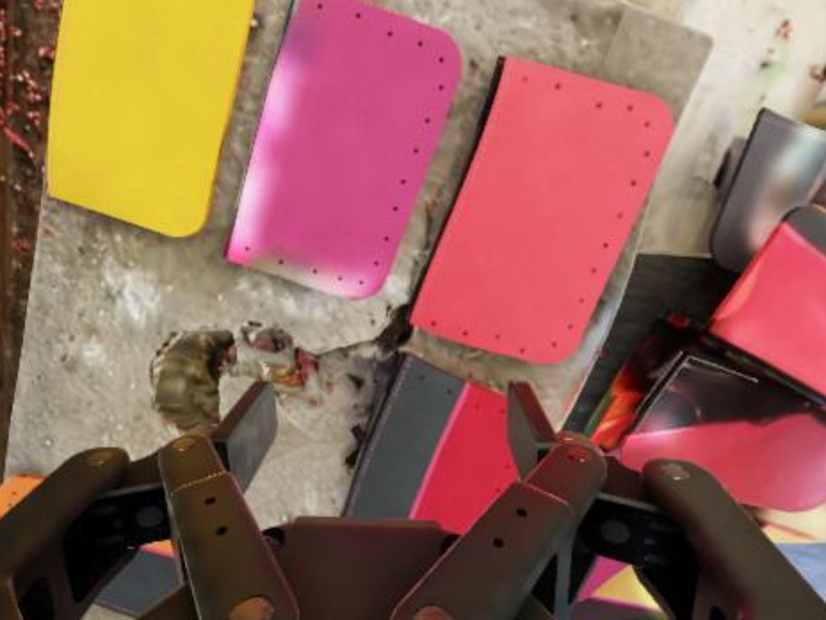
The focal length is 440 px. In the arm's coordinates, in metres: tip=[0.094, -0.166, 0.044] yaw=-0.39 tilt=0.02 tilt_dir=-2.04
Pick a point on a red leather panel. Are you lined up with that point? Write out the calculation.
Red leather panel: pixel (508, 253)
Where the gripper would land: (397, 343)
Error right in the picture: about 0.047 m
Error up in the picture: about 0.045 m
Picture right, in the arm's axes = (cos(yaw), sin(yaw)) = (cos(-0.39), sin(-0.39)) = (0.925, -0.380)
Picture up, in the arm's axes = (-sin(yaw), cos(yaw)) = (0.380, 0.925)
Move = error right * picture right + error up * picture up = 0.047 * (0.925, -0.380) + 0.045 * (0.380, 0.925) = (0.061, 0.024) m
New position = tip + move = (0.094, -0.166) + (0.061, 0.024) = (0.155, -0.142) m
Length of the move = sqrt(0.061^2 + 0.024^2) = 0.066 m
Lined up (within 0.02 m)? 0.066 >= 0.02, so no
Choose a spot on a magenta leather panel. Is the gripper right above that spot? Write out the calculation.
Magenta leather panel: pixel (332, 232)
Where the gripper would land: (397, 343)
Error right in the picture: about -0.026 m
Error up in the picture: about 0.055 m
Picture right, in the arm's axes = (cos(yaw), sin(yaw)) = (cos(-0.39), sin(-0.39)) = (0.925, -0.380)
Picture up, in the arm's axes = (-sin(yaw), cos(yaw)) = (0.380, 0.925)
Move = error right * picture right + error up * picture up = -0.026 * (0.925, -0.380) + 0.055 * (0.380, 0.925) = (-0.003, 0.061) m
New position = tip + move = (0.094, -0.166) + (-0.003, 0.061) = (0.091, -0.105) m
Length of the move = sqrt((-0.003)^2 + 0.061^2) = 0.061 m
Lined up (within 0.02 m)? 0.061 >= 0.02, so no
